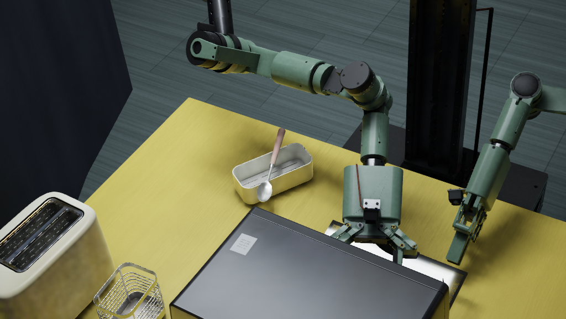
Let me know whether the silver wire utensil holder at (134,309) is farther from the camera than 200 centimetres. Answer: No.
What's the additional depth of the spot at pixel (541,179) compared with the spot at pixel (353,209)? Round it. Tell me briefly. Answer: 80 centimetres behind.
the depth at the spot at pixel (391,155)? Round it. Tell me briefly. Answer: About 228 centimetres.
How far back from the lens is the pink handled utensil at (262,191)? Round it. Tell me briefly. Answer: Maybe 160 centimetres.
